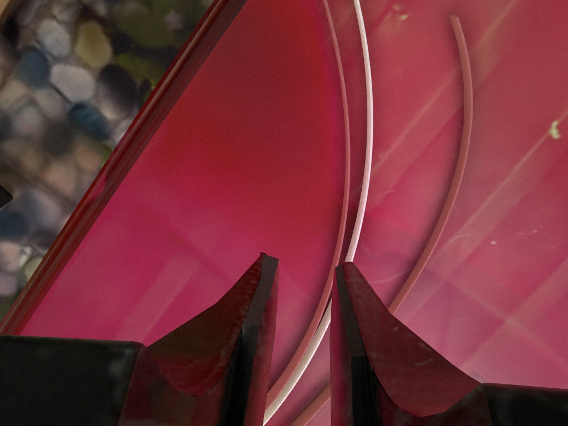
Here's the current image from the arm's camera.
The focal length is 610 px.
**Quick one: depth of the pink strip @ 285,379, in mm?**
approx. 237 millimeters

**The white strip @ 360,216: less than 100 millimeters from camera?**
no

**Could you check which is nearer to the camera, the point at 314,61 or the point at 511,329?**
the point at 314,61

**For my depth test, please say which of the point at 189,306 and the point at 341,410 is the farther object.**
the point at 189,306

